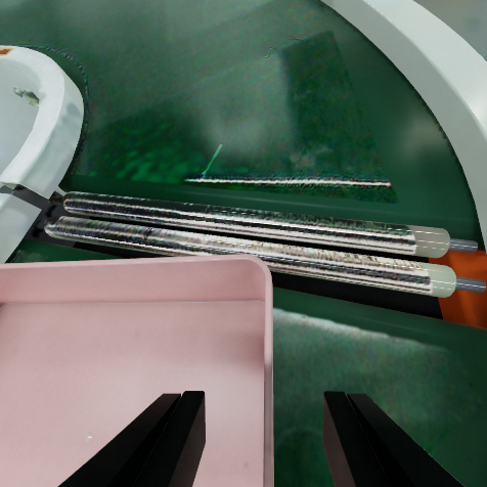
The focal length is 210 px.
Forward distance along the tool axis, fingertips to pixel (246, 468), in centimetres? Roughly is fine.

7 centimetres

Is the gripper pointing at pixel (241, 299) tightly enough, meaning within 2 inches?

yep

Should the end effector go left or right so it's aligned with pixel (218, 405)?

left

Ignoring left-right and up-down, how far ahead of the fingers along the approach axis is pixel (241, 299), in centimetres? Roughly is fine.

11 centimetres

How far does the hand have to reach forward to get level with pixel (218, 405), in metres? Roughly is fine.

0.08 metres

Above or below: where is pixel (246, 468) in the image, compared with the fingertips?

below

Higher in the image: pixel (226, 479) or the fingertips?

the fingertips

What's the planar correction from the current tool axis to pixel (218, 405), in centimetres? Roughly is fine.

4 centimetres to the left / 7 centimetres down

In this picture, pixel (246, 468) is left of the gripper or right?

left

